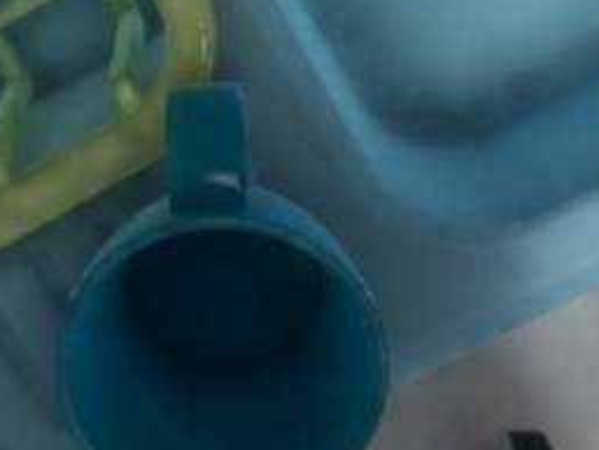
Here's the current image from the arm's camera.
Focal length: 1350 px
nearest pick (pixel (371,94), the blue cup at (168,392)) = The blue cup at (168,392).
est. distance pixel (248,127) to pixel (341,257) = 4.6 cm.
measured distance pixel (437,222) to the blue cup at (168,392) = 6.4 cm.
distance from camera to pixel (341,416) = 25.1 cm.
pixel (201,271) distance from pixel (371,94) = 7.7 cm.
